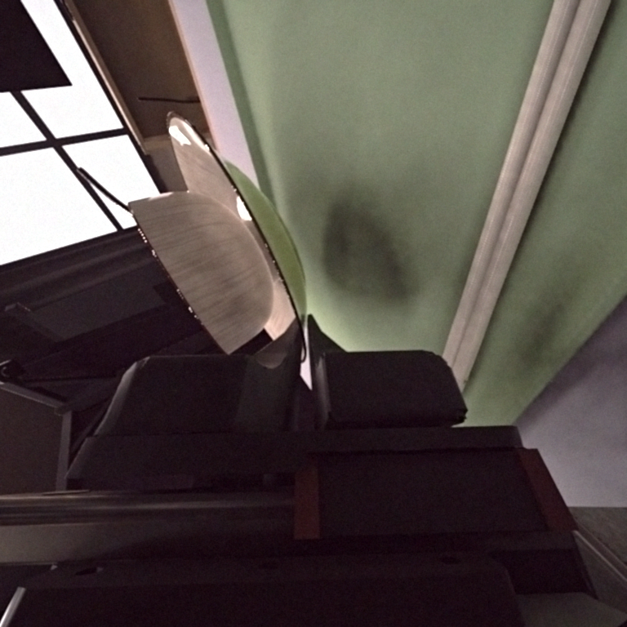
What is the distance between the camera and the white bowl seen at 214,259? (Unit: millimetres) The white bowl seen at 214,259 sits about 117 mm away.
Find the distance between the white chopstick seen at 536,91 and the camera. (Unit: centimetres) Depth: 6.0 cm.
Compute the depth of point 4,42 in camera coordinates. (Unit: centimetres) 83.0 cm or so.
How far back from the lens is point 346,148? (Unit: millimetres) It's roughly 130 mm from the lens.
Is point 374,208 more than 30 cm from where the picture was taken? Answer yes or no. No
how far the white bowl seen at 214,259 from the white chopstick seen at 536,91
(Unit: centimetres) I'd say 13.0 cm.
